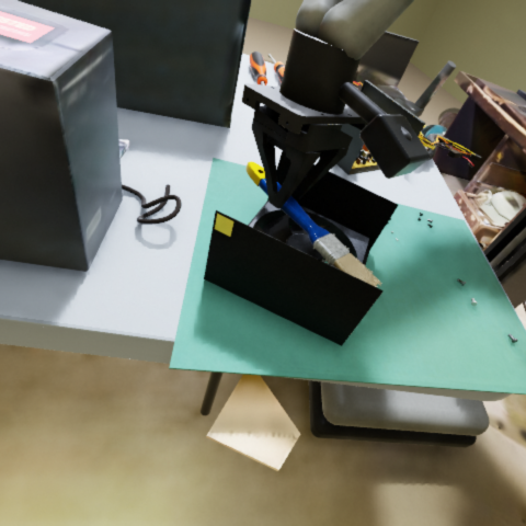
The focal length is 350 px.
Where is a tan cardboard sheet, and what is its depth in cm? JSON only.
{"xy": [240, 423], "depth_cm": 28.5}
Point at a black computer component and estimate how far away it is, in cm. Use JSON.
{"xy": [335, 296], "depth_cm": 27.7}
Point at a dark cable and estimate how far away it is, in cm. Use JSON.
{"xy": [146, 221], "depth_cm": 32.1}
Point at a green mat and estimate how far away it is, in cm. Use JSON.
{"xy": [470, 344], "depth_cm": 37.1}
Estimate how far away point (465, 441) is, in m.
0.961
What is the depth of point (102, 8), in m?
0.384
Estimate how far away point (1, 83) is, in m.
0.180
